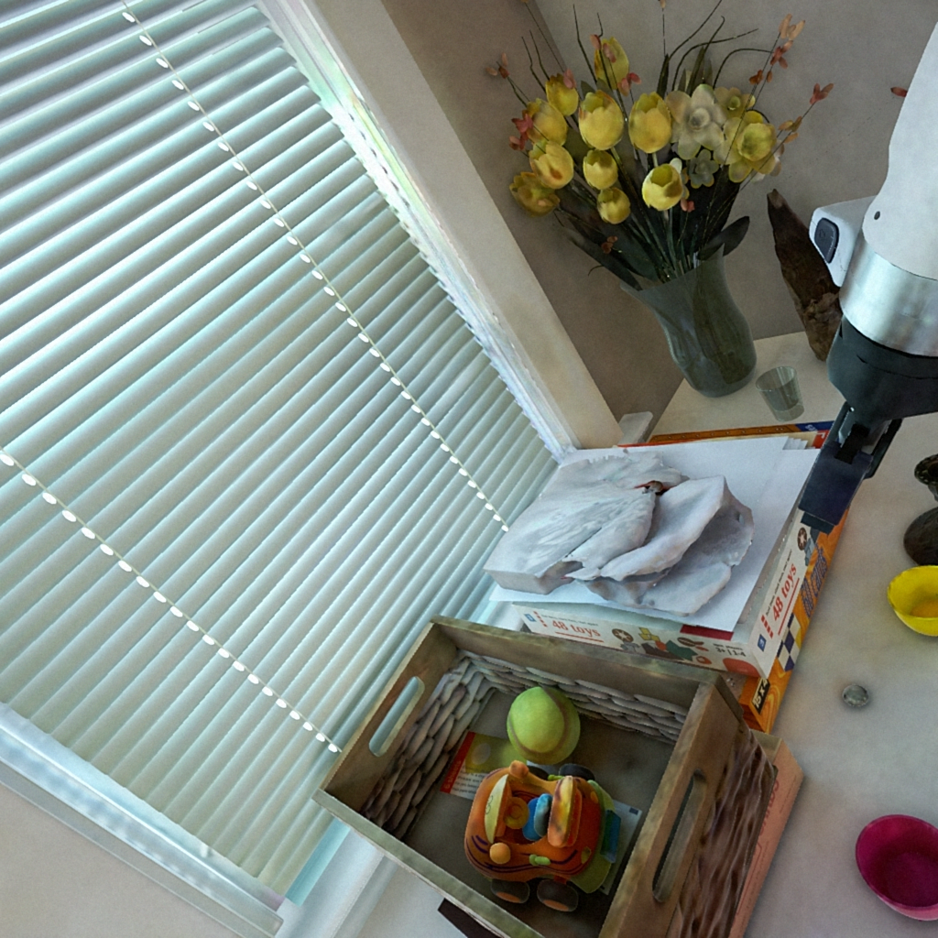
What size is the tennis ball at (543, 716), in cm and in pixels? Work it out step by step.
Physical span ≈ 6.2 cm
Opposite edges: (543, 687), (543, 764)
Span in the image = 764 − 687 = 77 px
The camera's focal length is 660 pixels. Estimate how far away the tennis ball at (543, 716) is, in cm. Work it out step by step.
Distance = focal length × physical span / span in the image = 660 × 6.2 / 77 = 53.1 cm
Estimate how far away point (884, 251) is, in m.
0.334
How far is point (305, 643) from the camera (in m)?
0.632
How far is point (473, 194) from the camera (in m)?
0.755
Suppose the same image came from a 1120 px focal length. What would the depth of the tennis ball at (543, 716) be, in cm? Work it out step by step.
Distance = focal length × physical span / span in the image = 1120 × 6.2 / 77 = 90.2 cm
